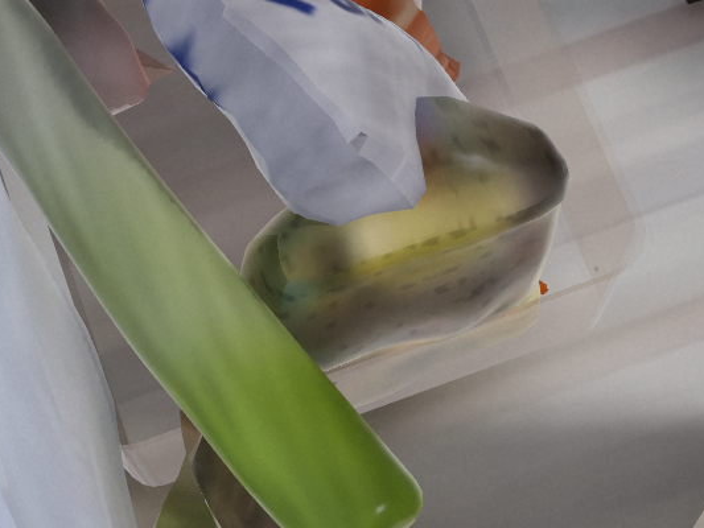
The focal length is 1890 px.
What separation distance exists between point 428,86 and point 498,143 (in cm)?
2.2

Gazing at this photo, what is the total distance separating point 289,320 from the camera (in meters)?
0.412

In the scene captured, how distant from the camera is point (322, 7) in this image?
1.251ft

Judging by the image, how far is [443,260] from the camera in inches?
16.29

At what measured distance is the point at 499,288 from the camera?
44.7 cm

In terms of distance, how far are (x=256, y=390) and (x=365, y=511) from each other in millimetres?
34

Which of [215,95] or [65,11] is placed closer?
[215,95]

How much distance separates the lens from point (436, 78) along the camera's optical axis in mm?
412

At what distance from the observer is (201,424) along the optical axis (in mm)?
398

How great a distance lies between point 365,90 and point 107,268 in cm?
7.0

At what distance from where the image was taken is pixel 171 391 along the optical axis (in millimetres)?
403

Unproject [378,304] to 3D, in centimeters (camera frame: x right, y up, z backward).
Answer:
(0.6, -0.9, -42.2)

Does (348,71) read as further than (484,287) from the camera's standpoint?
No

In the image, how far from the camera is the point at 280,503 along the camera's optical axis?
1.277 feet

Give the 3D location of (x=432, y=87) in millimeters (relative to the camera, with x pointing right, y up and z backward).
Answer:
(17, 38, -408)

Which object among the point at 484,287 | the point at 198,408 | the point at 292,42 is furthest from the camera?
the point at 484,287

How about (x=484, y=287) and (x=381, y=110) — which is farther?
(x=484, y=287)

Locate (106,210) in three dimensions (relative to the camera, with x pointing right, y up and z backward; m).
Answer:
(-0.053, 0.011, -0.404)

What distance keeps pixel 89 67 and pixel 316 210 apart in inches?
3.55

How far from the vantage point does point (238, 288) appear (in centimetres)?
40.3

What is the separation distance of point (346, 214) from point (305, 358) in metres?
0.034

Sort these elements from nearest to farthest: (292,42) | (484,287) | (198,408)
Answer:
1. (292,42)
2. (198,408)
3. (484,287)
